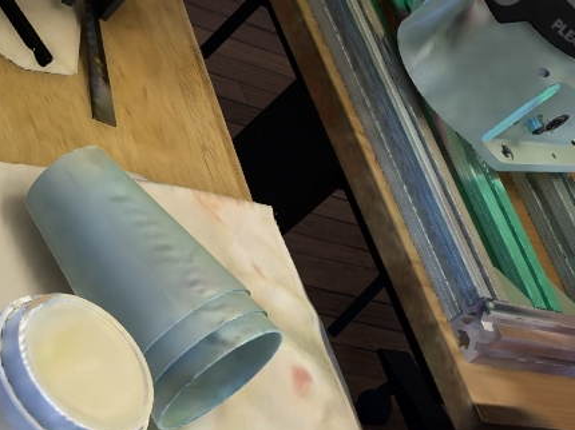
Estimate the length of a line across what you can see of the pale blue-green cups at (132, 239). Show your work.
Physical size ≈ 17.1 cm
Edge pixels: (77, 149), (230, 396)
Size in the image = sqrt((230 - 77)^2 + (396 - 149)^2) = 291 px
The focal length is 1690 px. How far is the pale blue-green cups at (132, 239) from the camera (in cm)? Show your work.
Depth = focal length * physical size / size in the image = 1690 * 17.1 / 291 = 99.3 cm
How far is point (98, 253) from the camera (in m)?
0.951
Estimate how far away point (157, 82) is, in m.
1.184
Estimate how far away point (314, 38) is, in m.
1.469
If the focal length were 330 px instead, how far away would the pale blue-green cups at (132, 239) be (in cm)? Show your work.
Depth = focal length * physical size / size in the image = 330 * 17.1 / 291 = 19.4 cm
